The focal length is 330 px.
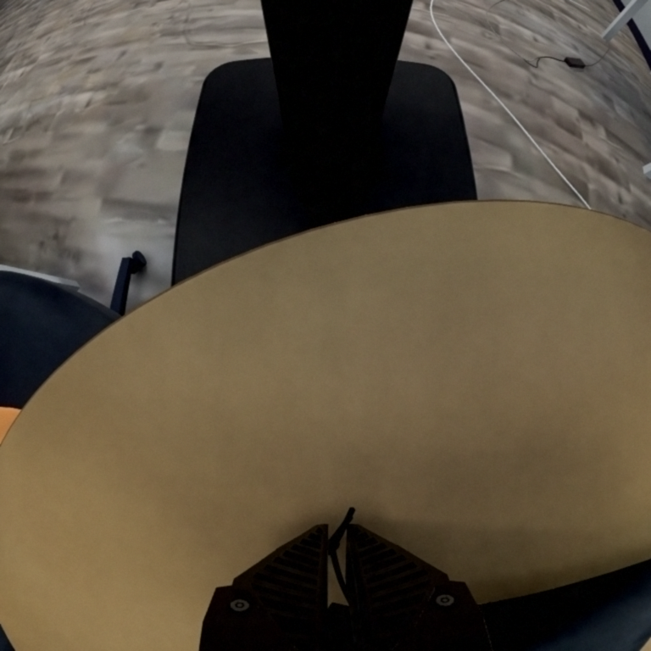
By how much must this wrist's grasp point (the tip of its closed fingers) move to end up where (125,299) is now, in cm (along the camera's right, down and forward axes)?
(-52.9, -15.4, 64.8)

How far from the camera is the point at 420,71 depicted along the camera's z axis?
558mm

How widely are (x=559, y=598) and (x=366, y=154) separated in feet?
1.977

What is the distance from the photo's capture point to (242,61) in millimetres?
557

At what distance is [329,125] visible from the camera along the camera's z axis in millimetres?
427

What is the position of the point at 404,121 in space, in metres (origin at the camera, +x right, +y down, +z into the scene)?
(0.158, -0.405, 0.552)

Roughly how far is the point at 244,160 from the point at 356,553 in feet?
2.028

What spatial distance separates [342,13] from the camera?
218 millimetres

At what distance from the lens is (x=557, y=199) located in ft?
2.858

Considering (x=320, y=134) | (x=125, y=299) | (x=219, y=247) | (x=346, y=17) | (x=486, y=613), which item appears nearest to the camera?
(x=486, y=613)

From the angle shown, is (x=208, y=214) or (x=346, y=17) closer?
(x=346, y=17)

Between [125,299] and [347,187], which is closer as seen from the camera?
[347,187]

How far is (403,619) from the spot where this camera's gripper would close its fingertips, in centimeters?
5.3

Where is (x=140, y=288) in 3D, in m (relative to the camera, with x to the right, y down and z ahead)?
(-0.541, -0.108, 0.849)

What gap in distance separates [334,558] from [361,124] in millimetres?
503

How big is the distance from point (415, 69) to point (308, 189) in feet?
1.337

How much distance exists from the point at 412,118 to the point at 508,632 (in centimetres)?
73.2

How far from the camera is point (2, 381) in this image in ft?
1.293

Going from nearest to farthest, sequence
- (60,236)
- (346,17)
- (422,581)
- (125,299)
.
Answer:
(422,581) < (346,17) < (125,299) < (60,236)

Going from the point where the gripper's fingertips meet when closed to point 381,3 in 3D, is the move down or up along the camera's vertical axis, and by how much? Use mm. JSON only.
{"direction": "up", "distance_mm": 392}

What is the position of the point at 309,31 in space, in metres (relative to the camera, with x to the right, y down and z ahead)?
(-0.016, -0.305, 0.244)

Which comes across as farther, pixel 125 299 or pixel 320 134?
pixel 125 299

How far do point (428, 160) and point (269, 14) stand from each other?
16.39 inches

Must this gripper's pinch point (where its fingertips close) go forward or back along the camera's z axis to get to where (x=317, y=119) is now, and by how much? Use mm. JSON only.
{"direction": "forward", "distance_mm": 308}

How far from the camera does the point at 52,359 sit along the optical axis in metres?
0.403

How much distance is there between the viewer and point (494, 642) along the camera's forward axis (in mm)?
81

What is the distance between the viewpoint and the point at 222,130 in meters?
0.549
